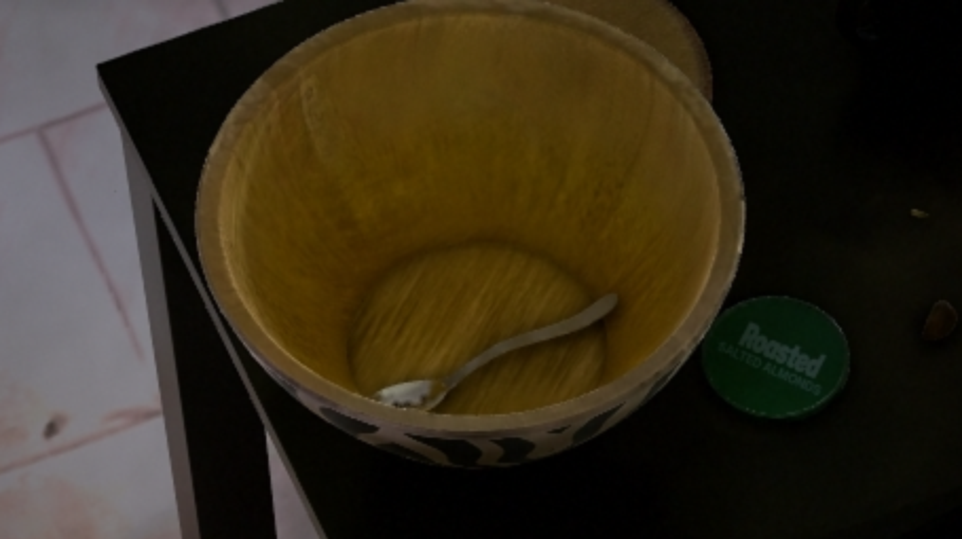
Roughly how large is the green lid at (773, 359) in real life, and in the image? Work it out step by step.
Physical size ≈ 8.9 cm
Endpoints: (699, 359), (849, 359)
Size in the image = 849 - 699 = 150 px
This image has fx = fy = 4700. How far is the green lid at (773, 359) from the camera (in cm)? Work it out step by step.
Depth = focal length * physical size / size in the image = 4700 * 8.9 / 150 = 278.9 cm
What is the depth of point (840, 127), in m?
2.888
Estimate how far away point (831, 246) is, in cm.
283.8
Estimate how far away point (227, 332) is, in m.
2.810
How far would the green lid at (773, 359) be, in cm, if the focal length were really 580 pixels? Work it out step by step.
Depth = focal length * physical size / size in the image = 580 * 8.9 / 150 = 34.4 cm
